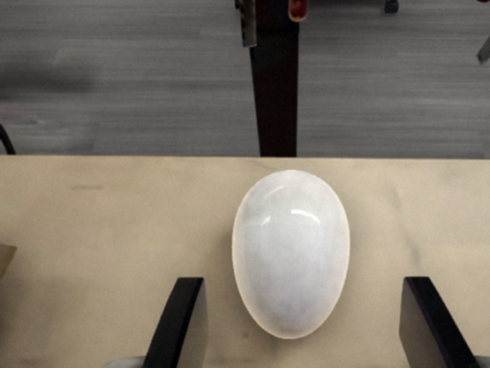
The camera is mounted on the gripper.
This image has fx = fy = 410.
Quick sanity check: is the spot at pixel (x=26, y=272) closer than 10 centimeters to the end effector tips?
Nope.
Based on the hand-eye camera, up or down to aim at the spot at pixel (x=133, y=161)?
Up.
Do I correct left or right to get aligned with the spot at pixel (x=133, y=161)?
Left.
Please report the up or down distance, in the wrist camera image, between the gripper's pointing line and the egg. [centimetres]
Up 0.4 centimeters.
How far ahead of the fingertips is the egg, measured along the gripper's pointing direction (centimetres)?
1.5 centimeters.
